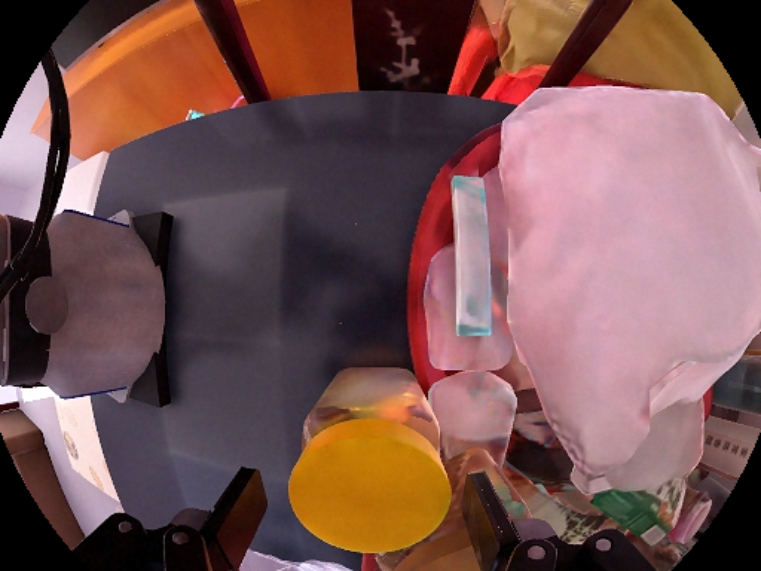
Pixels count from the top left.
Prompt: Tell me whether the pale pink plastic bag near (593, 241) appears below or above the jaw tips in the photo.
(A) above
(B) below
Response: (A)

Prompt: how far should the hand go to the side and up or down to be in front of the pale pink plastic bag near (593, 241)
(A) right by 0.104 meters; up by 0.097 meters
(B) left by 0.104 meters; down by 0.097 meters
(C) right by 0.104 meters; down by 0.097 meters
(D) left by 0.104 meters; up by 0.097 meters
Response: (A)

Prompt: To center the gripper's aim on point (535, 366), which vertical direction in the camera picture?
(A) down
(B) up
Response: (B)

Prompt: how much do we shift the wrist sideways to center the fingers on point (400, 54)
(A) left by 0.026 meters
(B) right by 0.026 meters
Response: (B)

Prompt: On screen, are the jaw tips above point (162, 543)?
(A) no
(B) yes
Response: (B)

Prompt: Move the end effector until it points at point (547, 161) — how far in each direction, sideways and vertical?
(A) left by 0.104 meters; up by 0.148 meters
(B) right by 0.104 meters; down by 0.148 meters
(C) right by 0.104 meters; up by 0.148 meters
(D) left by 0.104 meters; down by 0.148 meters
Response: (C)

